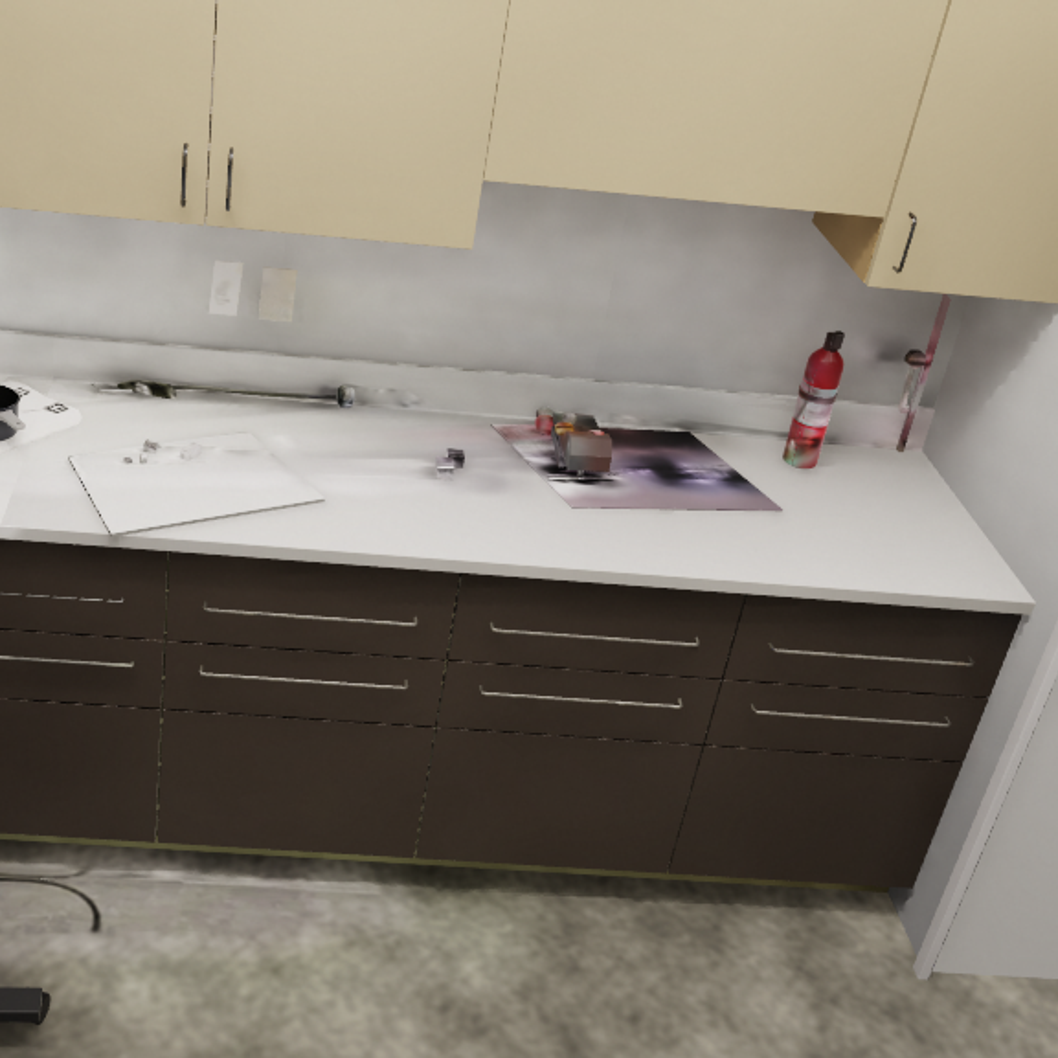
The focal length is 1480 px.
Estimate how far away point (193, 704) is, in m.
2.91
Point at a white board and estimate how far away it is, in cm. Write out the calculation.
Pixel: (243, 485)
Edges: (88, 495), (284, 462)
Size in the image = √((284 - 88)² + (495 - 462)²) = 199 px
Physical size ≈ 40.7 cm
Depth = focal length × physical size / size in the image = 1480 × 40.7 / 199 = 302.7 cm
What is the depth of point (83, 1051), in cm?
274.7
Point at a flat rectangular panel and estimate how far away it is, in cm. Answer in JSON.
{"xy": [640, 467], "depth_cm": 311.1}
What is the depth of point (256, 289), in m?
3.11
